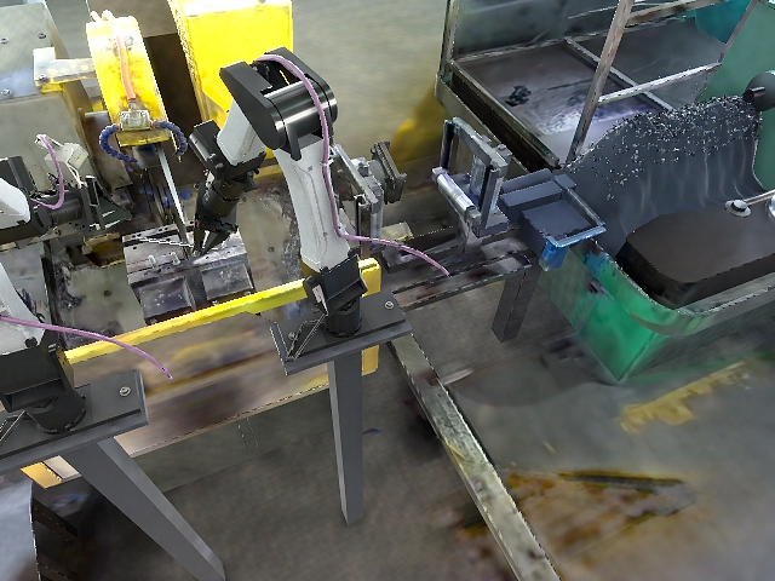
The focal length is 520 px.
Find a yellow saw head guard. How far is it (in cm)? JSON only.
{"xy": [98, 32], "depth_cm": 108.1}
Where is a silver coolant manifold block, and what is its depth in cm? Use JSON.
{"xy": [143, 118], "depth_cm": 102.2}
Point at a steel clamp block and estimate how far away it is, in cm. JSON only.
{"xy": [137, 253], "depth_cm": 112.0}
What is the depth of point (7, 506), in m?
1.351
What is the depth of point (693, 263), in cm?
158.8
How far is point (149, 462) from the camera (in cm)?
153.5
